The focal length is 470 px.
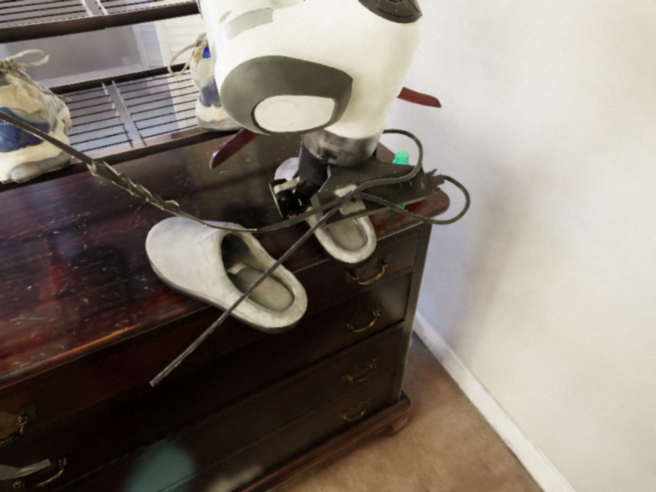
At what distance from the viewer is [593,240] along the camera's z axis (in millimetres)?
863

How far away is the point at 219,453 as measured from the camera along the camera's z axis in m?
0.924

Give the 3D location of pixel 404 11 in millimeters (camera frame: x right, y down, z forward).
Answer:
(60, -183, 363)

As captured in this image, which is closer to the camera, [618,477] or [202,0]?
[202,0]

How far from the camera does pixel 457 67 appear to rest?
3.401 ft

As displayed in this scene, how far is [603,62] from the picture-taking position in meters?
0.743

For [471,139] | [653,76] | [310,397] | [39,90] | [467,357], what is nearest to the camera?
[39,90]

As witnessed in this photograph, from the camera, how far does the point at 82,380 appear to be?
24.68 inches

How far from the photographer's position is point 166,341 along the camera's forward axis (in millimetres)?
663

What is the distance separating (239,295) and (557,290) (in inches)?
28.04

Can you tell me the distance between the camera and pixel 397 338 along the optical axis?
1.024 metres

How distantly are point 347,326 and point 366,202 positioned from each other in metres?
0.456

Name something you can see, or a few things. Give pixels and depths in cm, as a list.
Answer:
- clothes hanger [218, 155]: 68.5 cm
- black wire rack [91, 83]: 82.7 cm
- dresser drawer [348, 377]: 100.5 cm

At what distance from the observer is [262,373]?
2.778ft

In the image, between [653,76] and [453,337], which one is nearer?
[653,76]

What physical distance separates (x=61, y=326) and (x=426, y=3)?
982mm

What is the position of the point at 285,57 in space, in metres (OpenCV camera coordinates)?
(-0.033, -0.146, 0.360)

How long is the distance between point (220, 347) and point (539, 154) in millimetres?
697
